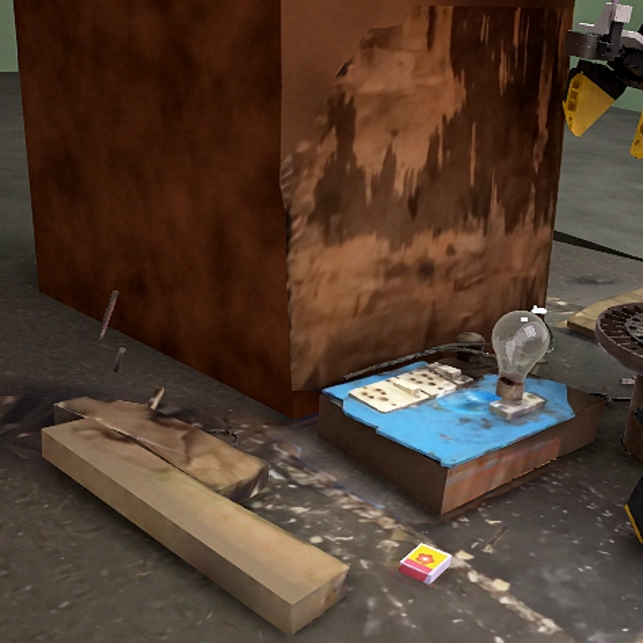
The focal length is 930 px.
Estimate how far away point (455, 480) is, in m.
0.822
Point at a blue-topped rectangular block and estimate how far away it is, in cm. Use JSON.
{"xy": [381, 419], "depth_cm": 88.8}
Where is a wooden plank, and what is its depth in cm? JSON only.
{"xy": [191, 529], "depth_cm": 72.7}
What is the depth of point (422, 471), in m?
0.834
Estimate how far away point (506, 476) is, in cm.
87.7
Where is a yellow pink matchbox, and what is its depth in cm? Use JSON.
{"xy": [430, 567], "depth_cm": 73.8}
